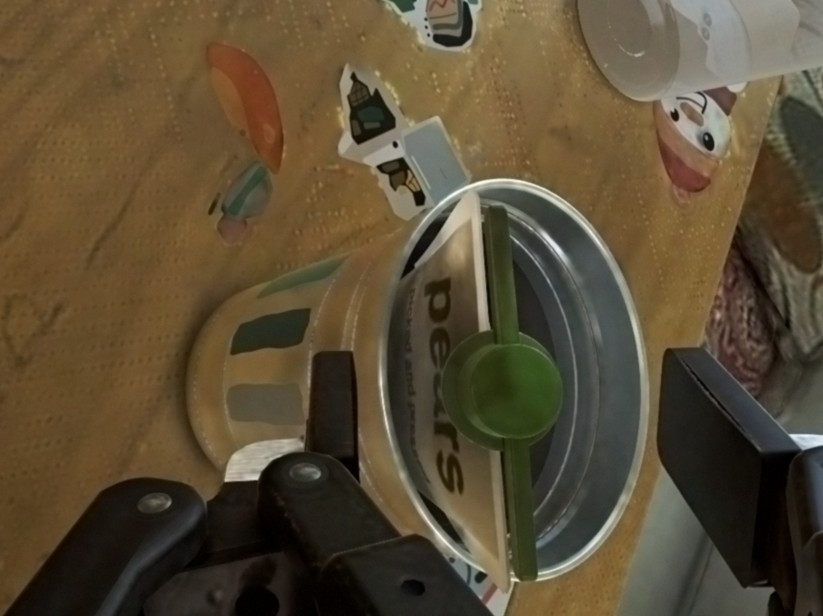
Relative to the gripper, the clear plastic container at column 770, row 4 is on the right.
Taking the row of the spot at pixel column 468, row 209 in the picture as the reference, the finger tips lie below it.
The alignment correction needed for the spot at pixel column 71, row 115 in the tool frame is 0.115 metres left and 0.024 metres up.
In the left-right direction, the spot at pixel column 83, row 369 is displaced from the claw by 0.108 metres left.
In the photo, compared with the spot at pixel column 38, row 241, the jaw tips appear lower.
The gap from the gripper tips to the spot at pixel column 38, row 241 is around 0.174 metres.
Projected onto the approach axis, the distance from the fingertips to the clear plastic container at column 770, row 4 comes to 0.244 metres.
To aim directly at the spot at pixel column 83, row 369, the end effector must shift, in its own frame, down.
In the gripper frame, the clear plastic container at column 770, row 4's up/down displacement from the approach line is 0.055 metres up.
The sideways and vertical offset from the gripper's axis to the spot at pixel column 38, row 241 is 0.122 metres left and 0.012 metres down.
